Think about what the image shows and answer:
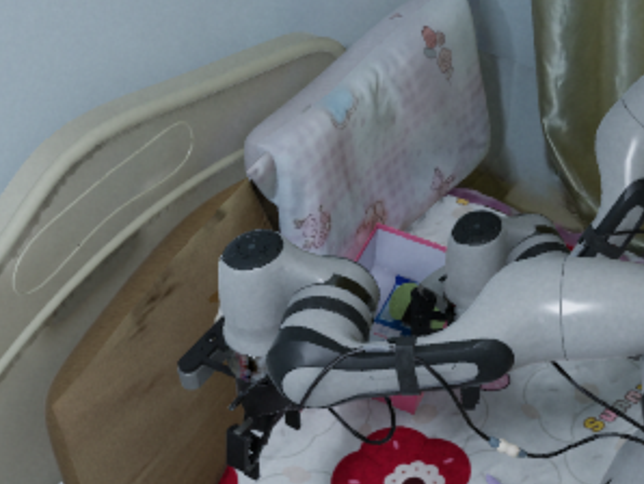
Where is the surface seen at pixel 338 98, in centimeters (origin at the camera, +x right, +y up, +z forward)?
(2.8, 24.5, 225.8)

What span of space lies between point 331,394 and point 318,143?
87.2 centimetres

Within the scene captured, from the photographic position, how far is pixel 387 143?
237.8 cm

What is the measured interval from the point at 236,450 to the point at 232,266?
267mm

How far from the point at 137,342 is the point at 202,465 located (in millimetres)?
235

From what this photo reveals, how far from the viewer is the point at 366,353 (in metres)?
1.379

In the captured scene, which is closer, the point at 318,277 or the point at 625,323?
the point at 625,323

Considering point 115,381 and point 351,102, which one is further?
point 351,102

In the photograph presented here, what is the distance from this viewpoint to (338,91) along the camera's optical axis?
7.451 feet

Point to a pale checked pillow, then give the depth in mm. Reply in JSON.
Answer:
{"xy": [366, 158], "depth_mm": 2338}

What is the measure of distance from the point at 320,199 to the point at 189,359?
0.706 m

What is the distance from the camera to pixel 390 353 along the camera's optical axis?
1.373 metres

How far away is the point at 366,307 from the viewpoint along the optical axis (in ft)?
4.775

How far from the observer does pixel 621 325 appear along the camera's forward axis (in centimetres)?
134.6

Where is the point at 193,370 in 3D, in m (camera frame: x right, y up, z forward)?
(-0.153, -0.153, 1.579)

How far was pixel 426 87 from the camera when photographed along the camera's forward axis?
7.923 feet

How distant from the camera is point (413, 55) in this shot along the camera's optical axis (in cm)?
237.6

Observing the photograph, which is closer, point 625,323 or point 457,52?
point 625,323
